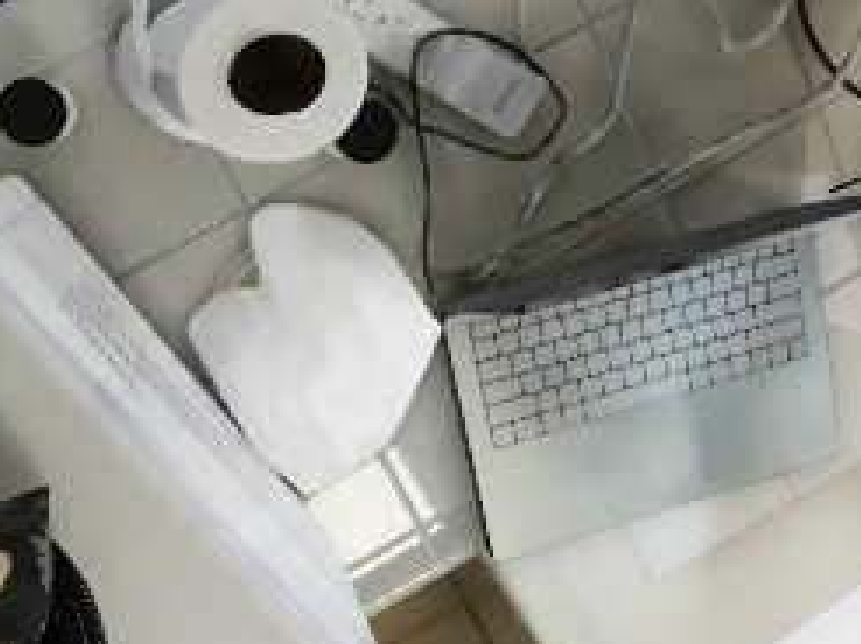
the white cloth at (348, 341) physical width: 16.0 centimeters.
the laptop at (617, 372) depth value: 82.5 centimeters.
